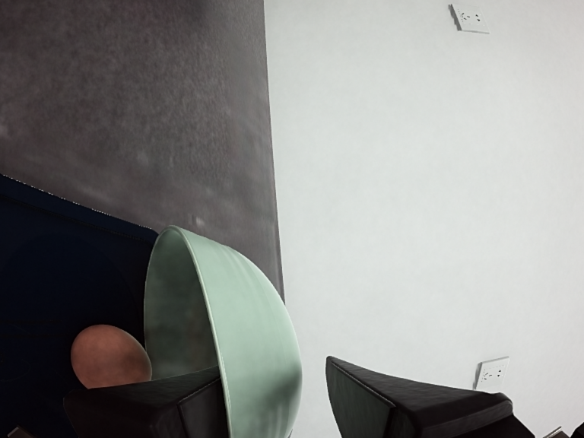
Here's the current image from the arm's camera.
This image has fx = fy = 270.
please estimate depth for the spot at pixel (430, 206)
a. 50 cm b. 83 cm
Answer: a
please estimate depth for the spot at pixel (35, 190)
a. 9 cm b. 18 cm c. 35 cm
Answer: a
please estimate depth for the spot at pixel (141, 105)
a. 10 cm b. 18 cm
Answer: b
